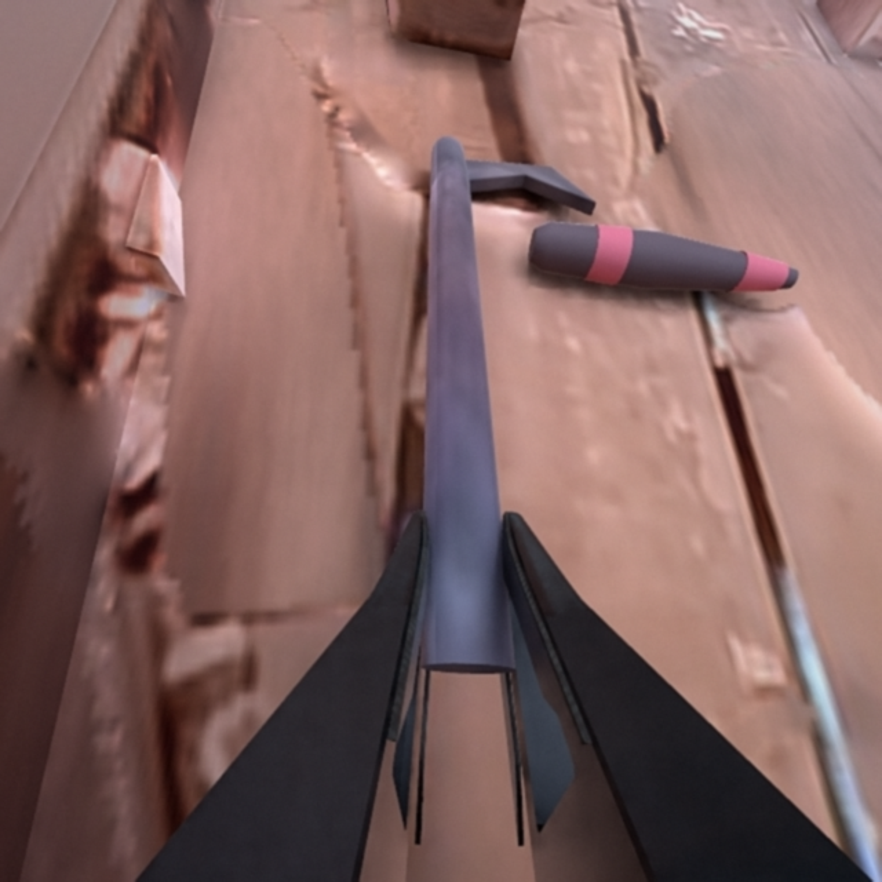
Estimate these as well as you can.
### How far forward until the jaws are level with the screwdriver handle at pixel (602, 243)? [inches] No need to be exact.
6 inches

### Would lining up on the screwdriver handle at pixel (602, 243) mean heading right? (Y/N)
Y

